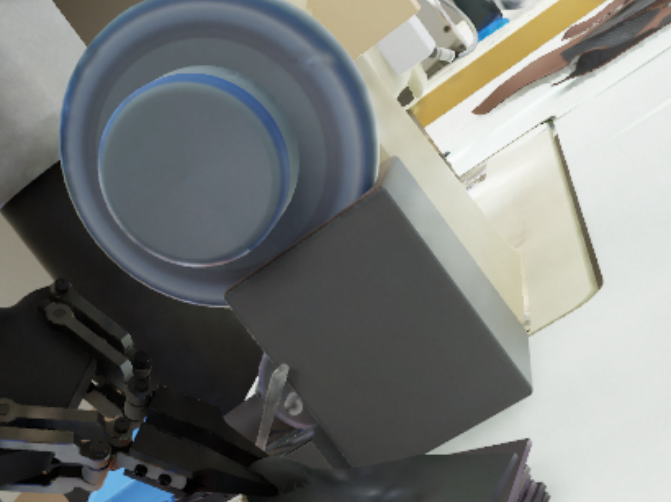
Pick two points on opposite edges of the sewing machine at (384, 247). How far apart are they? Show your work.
Physical size: about 22.3 cm
Endpoints: (144, 0), (528, 395)
Apparent size = sqrt((528 - 144)^2 + (395 - 0)^2) = 551 px
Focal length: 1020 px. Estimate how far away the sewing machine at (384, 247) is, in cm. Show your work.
Depth = focal length * physical size / apparent size = 1020 * 22.3 / 551 = 41.3 cm
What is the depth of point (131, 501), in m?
1.444
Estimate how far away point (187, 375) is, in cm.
95.4
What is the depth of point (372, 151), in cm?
40.9
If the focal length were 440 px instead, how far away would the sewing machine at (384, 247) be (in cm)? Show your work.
Depth = focal length * physical size / apparent size = 440 * 22.3 / 551 = 17.8 cm
